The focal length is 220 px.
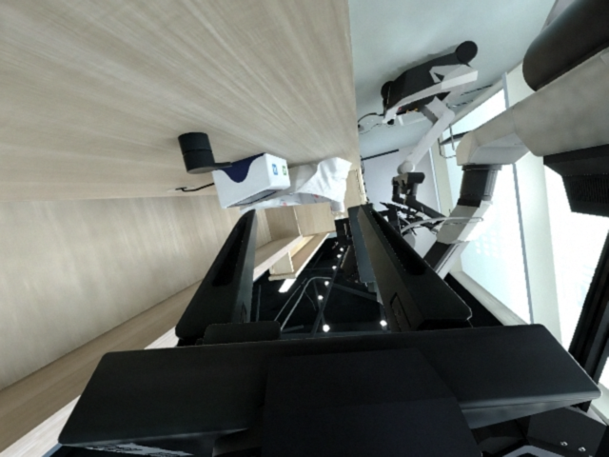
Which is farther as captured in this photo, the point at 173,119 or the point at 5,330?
the point at 5,330

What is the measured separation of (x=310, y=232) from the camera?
1.075 m

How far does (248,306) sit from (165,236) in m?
0.553

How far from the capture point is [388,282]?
90 mm

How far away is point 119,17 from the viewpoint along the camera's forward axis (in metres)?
0.094

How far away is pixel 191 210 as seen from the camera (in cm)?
64.1

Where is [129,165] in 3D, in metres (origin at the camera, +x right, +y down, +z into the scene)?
(-0.217, -0.079, 0.277)

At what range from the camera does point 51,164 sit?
0.731 feet

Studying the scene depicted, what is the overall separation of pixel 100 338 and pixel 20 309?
0.364ft

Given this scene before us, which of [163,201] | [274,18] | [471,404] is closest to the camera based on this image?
[471,404]

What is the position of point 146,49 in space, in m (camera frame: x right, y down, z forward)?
(-0.080, -0.091, 0.113)

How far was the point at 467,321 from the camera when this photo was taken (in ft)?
0.224

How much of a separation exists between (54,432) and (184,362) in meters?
0.317

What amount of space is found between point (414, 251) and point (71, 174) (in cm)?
37.2

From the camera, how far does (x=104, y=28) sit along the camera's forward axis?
9.7cm

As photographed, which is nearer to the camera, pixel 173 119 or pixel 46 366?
pixel 173 119

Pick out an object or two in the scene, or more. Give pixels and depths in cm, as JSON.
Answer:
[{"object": "white barcode scanner", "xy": [254, 180], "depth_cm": 36.6}]

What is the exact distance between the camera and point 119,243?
443 millimetres
